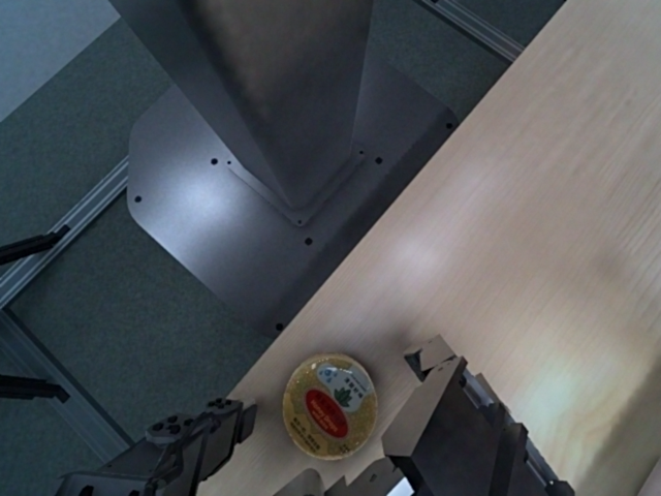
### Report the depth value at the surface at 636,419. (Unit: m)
I'd estimate 0.178 m.

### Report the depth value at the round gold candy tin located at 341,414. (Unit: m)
I'd estimate 0.159 m.

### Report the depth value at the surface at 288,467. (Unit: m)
I'd estimate 0.173 m.

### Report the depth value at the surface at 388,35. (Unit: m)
I'd estimate 0.881 m.

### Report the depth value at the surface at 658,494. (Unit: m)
I'd estimate 0.160 m.

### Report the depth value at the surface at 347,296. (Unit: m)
I'd estimate 0.190 m.

